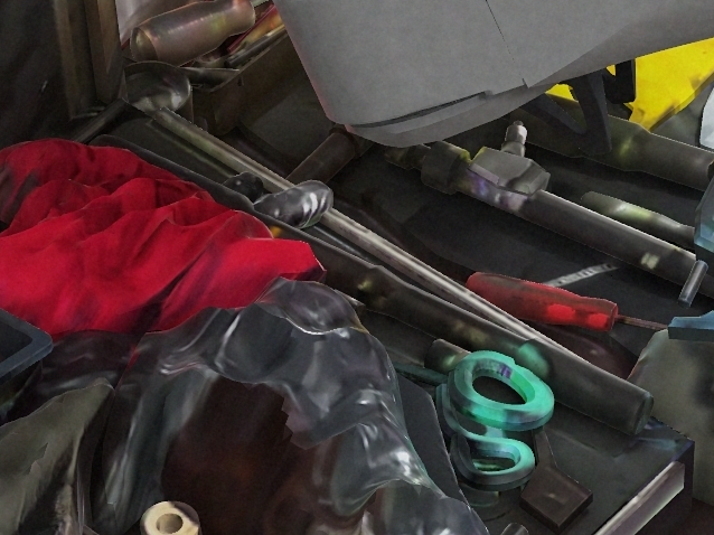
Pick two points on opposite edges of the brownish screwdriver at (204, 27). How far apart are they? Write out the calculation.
Physical size ≈ 7.0 cm
Endpoints: (132, 53), (253, 10)
Size in pixels = sqrt((253 - 132)^2 + (53 - 10)^2) = 128 px
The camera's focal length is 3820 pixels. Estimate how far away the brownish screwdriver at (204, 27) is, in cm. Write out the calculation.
Depth = focal length * physical size / size in pixels = 3820 * 7.0 / 128 = 208.9 cm
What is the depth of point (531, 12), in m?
1.404
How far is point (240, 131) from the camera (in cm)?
204.8
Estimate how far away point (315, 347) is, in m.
1.757
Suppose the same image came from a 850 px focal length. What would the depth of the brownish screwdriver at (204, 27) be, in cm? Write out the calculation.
Depth = focal length * physical size / size in pixels = 850 * 7.0 / 128 = 46.5 cm
